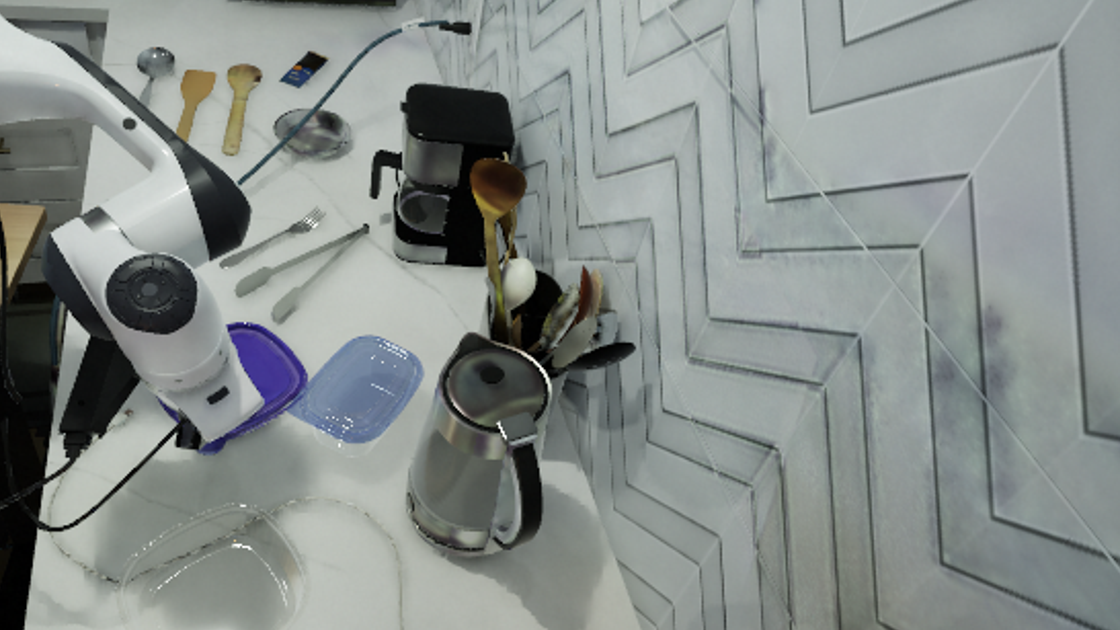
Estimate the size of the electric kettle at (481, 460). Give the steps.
Physical span ≈ 24.6 cm
Edge pixels: (463, 547), (507, 344)
Span in the image = √((507 − 463)² + (547 − 344)²) = 208 px
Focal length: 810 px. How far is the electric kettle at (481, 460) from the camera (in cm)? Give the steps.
Depth = focal length × physical span ÷ span in the image = 810 × 24.6 ÷ 208 = 95.8 cm
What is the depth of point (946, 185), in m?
0.51
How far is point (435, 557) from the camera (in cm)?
97.1
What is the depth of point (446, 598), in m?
0.94
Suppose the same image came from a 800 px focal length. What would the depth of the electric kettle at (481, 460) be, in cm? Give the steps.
Depth = focal length × physical span ÷ span in the image = 800 × 24.6 ÷ 208 = 94.6 cm
